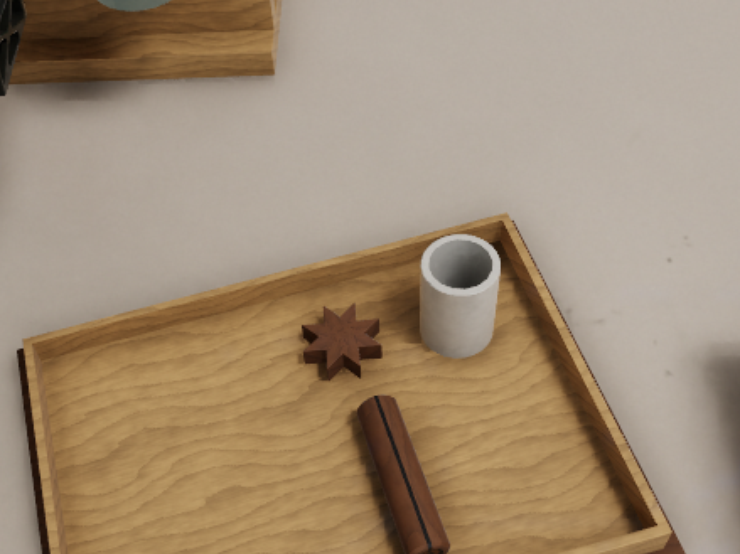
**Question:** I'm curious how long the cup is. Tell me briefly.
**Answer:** My estimate is 1.6 inches.

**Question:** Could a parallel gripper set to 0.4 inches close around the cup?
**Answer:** no

